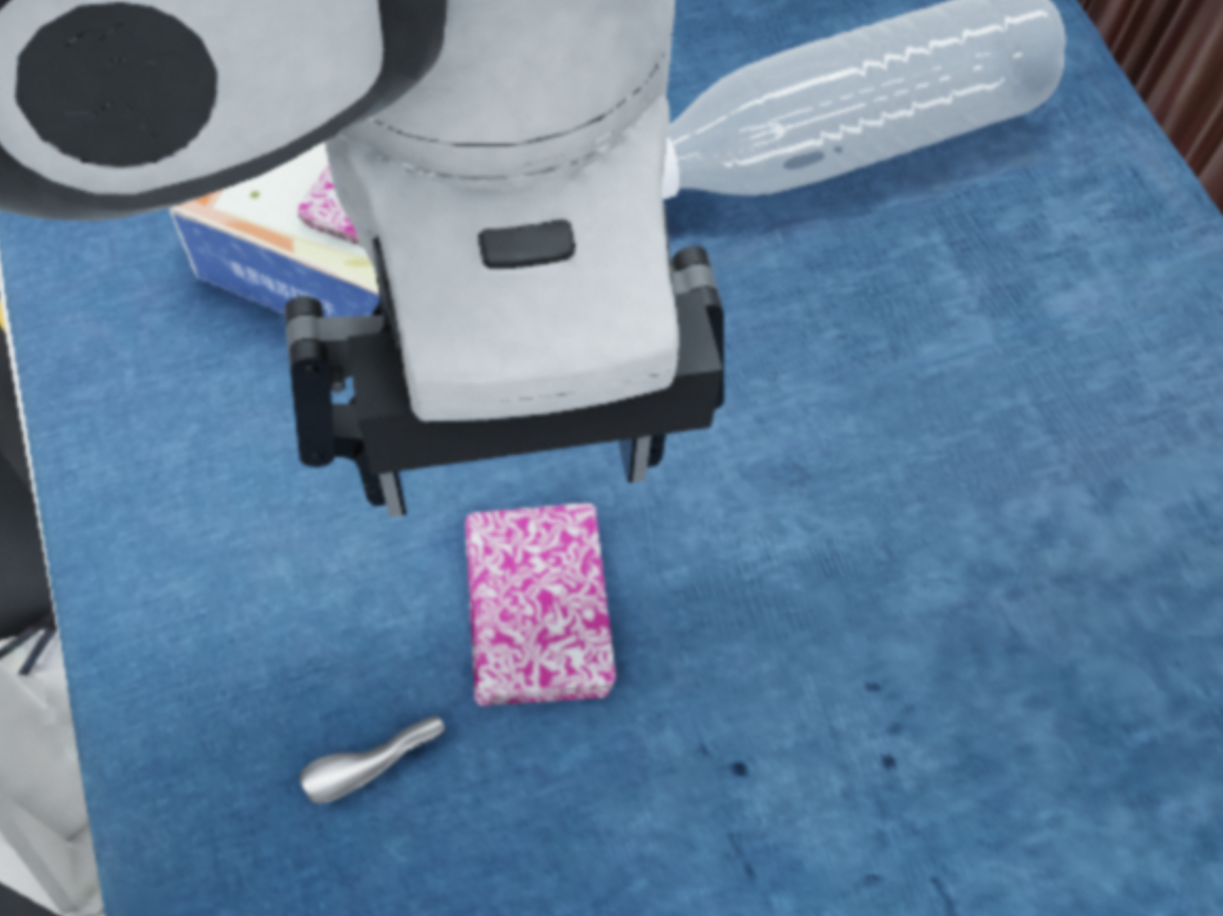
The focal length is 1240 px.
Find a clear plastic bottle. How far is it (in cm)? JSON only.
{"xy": [915, 68], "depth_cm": 59.8}
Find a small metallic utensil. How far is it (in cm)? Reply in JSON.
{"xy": [324, 771], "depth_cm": 50.5}
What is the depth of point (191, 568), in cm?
54.6
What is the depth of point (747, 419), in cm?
58.4
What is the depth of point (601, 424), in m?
0.318
